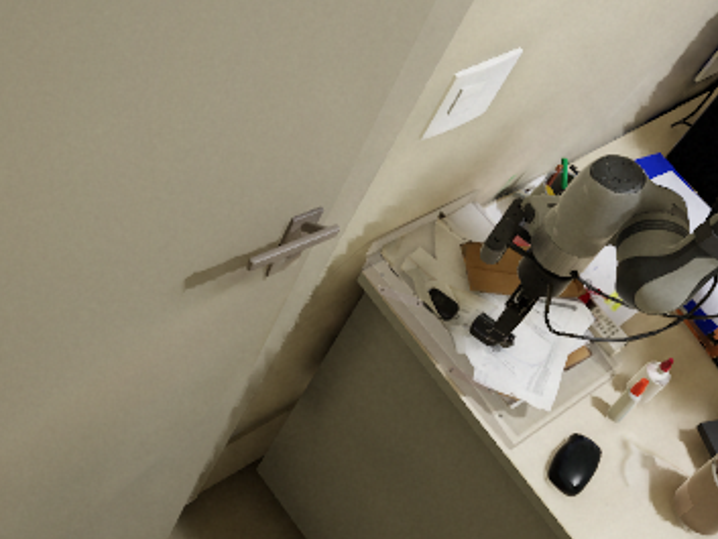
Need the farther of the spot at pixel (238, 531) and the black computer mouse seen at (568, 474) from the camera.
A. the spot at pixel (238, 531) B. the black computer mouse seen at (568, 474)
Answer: A
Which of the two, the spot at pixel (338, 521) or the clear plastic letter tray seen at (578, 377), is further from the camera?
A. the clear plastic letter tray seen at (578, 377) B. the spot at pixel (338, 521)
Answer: B
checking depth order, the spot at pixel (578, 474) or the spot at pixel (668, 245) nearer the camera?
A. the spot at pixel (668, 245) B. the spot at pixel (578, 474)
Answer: A
